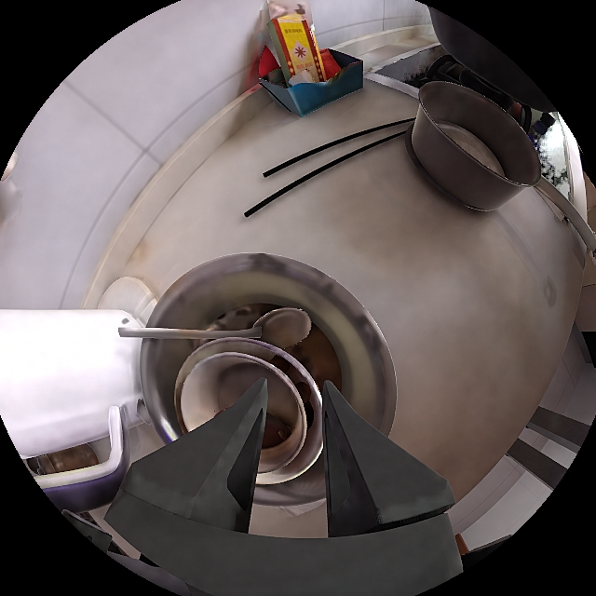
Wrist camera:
Please give distance of the steel spoon near 295,329 from the dark grey saucepan near 456,160.
Approx. 225 millimeters
Depth of the yellow red box near 293,51 from the viewer?
Approx. 163 millimeters
Which is closer to the camera if you compare the point at 198,342 and the cup near 199,405?
The cup near 199,405
How far is the steel spoon near 295,329 from where the picture was taken?
Approx. 201 millimeters
i need the depth for the blue holder near 300,96
Approx. 202 millimeters
